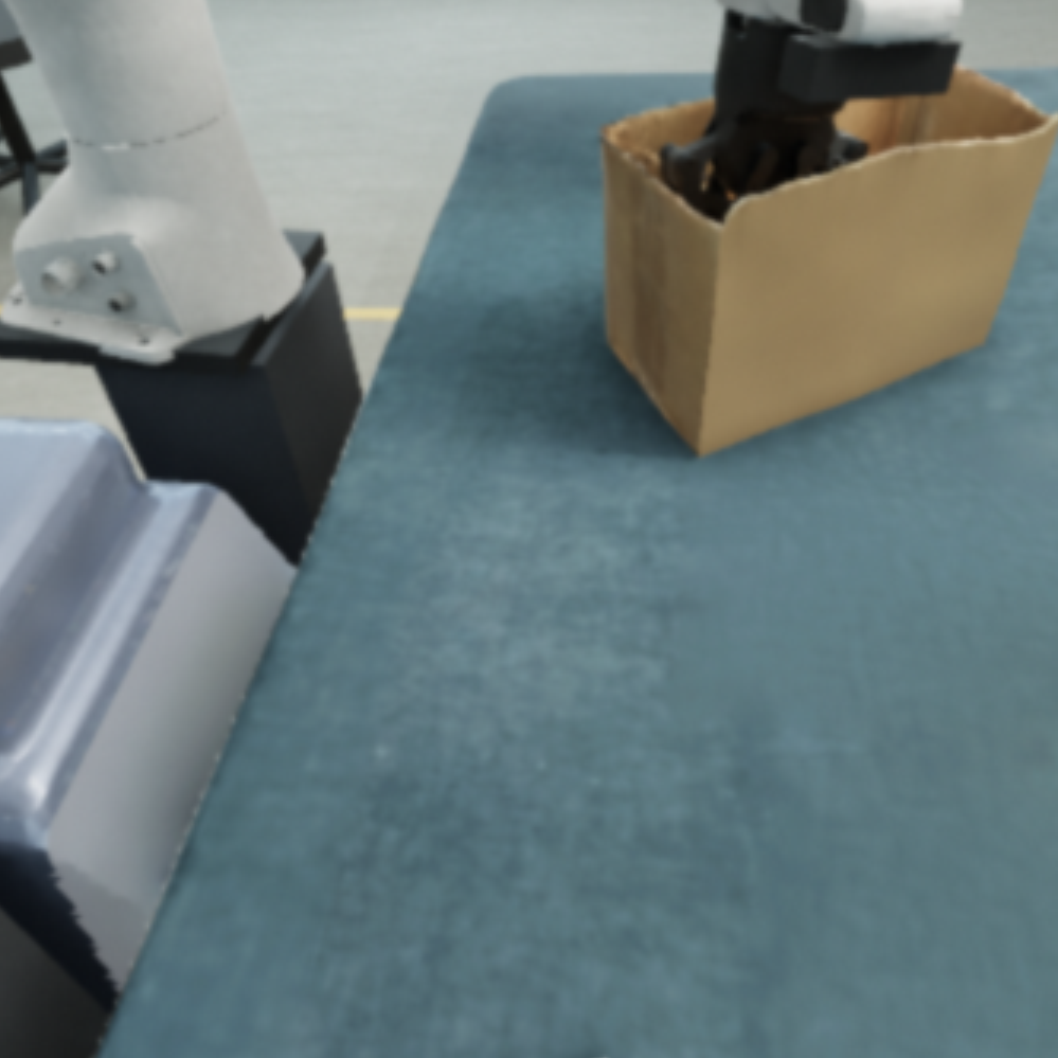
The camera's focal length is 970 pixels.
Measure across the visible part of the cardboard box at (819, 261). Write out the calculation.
Physical span ~ 25.8 cm
Endpoints: (603, 289), (1022, 235)
Span in the image = sqrt((1022 - 603)**2 + (289 - 235)**2) = 422 px
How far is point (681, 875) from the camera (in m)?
0.404
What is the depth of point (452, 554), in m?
0.544
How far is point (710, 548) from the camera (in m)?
0.536
